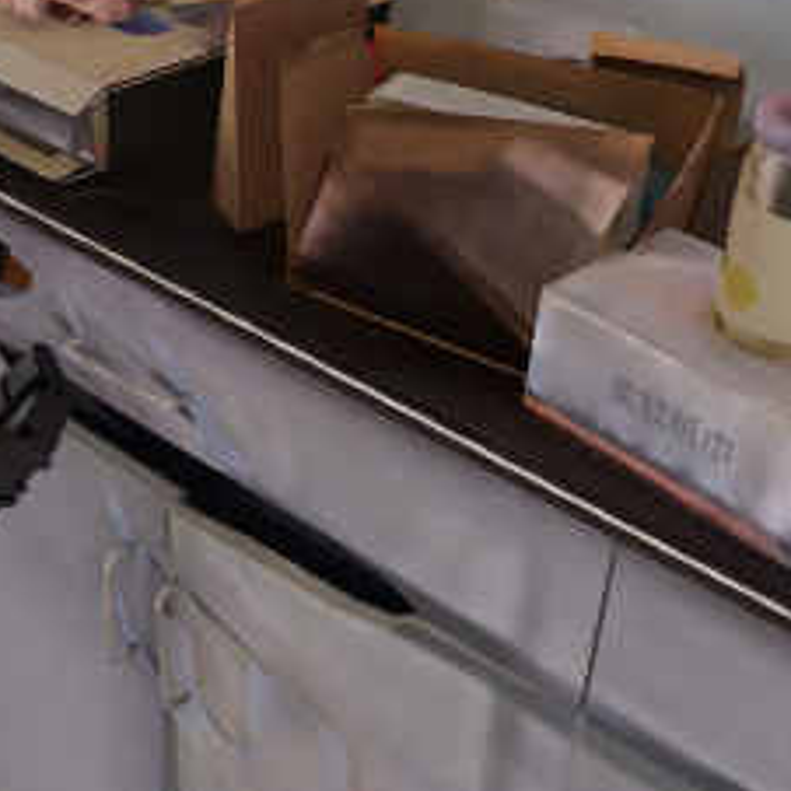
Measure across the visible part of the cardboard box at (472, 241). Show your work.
Real span ≈ 18.6 cm
Edge pixels: (449, 349), (514, 49)
Span in the image = √((514 − 449)² + (349 − 49)²) = 307 px
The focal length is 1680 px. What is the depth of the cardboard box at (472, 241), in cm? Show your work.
Distance from the camera = focal length × real span / span in the image = 1680 × 18.6 / 307 = 101.8 cm
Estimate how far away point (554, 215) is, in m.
0.933
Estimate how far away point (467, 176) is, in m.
0.943
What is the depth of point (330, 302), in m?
1.024
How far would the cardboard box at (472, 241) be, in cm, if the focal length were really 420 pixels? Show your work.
Distance from the camera = focal length × real span / span in the image = 420 × 18.6 / 307 = 25.4 cm
